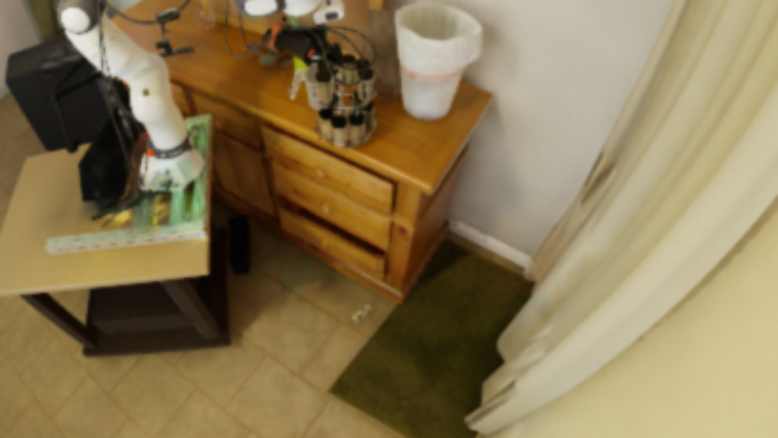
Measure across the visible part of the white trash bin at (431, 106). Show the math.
Real size: about 15.1 cm
Opposite edges: (403, 94), (452, 97)
Size in the image = sqrt((452 - 403)^2 + (97 - 94)^2) = 49 px
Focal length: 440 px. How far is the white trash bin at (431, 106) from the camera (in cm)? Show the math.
Distance = focal length * real size / size in the image = 440 * 15.1 / 49 = 135.6 cm
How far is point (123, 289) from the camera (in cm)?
171.8
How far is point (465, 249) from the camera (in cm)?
205.5
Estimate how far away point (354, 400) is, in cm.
164.5
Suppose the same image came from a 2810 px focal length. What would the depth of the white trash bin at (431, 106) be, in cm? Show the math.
Distance = focal length * real size / size in the image = 2810 * 15.1 / 49 = 865.9 cm
